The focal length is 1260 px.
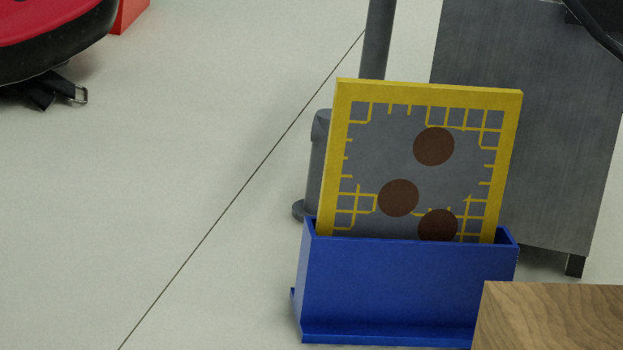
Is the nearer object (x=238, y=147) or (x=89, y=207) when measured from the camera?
(x=89, y=207)

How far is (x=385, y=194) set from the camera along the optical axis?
65.2 cm

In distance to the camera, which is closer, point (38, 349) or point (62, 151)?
point (38, 349)

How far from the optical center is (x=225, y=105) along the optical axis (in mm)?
961

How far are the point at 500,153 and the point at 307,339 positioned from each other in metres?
0.14

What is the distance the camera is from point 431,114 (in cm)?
63.7

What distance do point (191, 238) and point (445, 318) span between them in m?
0.17

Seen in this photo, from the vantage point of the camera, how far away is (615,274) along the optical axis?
77.8cm

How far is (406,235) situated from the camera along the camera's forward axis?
664 millimetres

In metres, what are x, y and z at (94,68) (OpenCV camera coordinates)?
(-0.172, -0.085, 1.000)

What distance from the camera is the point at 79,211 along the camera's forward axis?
766 mm

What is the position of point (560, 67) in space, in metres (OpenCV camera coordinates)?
(0.142, -0.061, 0.718)

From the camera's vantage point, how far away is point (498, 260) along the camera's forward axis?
2.185 feet

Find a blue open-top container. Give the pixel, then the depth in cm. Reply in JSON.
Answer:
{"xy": [386, 275], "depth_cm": 66.0}

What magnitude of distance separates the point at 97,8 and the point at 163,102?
85mm

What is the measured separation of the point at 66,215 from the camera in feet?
2.49

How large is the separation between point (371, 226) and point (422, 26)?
1.959 feet

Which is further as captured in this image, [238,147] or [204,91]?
[204,91]
